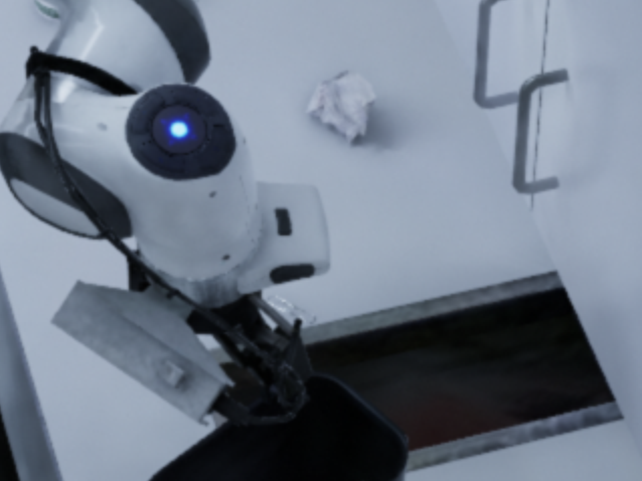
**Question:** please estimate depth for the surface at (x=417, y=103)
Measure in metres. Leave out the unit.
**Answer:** 2.6

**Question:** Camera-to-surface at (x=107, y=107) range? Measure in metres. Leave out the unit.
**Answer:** 1.9

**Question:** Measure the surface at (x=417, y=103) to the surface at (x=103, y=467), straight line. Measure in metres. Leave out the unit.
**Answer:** 0.5

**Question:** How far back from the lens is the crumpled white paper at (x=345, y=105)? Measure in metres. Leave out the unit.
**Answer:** 2.6

